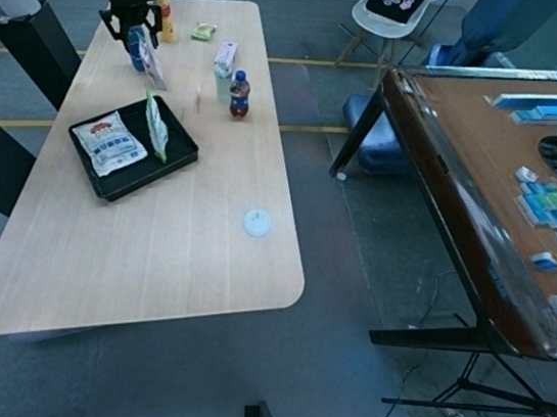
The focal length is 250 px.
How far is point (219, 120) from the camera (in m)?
0.82
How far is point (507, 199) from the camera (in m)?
0.71
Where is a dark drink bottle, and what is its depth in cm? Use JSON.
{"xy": [240, 110], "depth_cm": 79.7}
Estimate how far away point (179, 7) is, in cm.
118.0
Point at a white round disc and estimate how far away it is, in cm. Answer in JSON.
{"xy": [250, 222], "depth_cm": 64.2}
